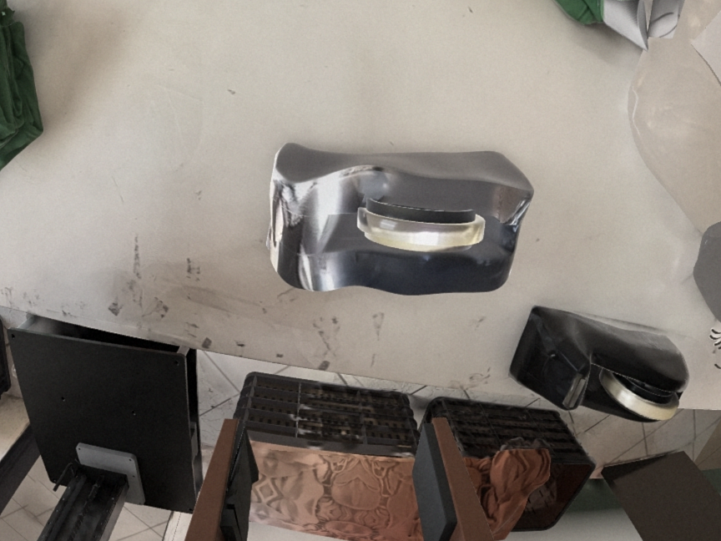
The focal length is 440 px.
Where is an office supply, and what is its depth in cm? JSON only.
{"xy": [403, 235], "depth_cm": 25.1}
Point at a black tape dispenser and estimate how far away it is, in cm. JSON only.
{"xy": [558, 341], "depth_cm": 34.2}
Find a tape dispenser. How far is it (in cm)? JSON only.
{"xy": [324, 238], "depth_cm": 30.6}
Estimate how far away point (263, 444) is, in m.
1.075
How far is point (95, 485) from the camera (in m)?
0.902
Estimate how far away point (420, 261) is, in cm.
28.3
